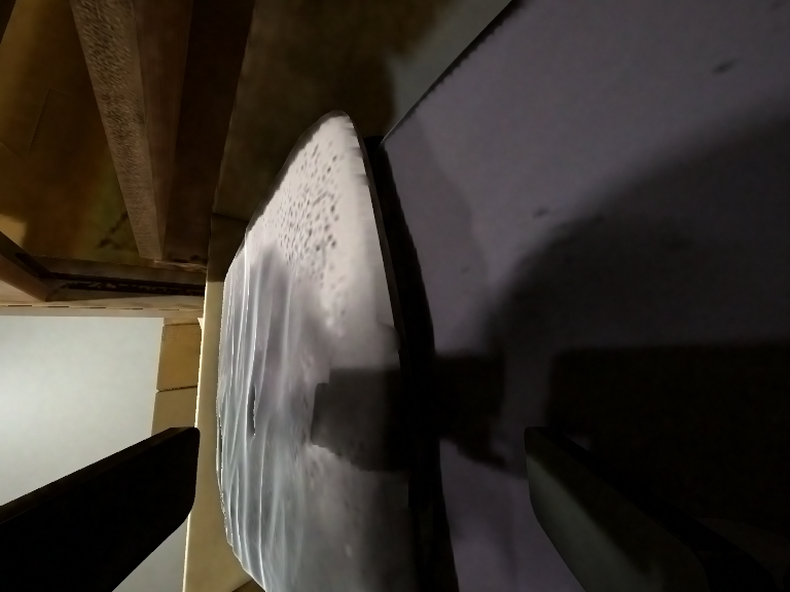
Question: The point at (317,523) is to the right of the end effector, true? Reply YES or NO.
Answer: NO

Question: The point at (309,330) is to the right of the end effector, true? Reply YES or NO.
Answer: NO

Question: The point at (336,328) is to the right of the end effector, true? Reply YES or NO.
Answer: NO

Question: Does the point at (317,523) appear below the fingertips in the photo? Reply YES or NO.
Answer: YES

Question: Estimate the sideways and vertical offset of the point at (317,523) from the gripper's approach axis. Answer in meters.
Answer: left 0.019 m, down 0.031 m

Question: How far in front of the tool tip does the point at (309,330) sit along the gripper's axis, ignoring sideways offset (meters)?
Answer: 0.024 m

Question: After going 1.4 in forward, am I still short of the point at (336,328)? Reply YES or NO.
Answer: NO

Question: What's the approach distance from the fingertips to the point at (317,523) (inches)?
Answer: 0.5 in

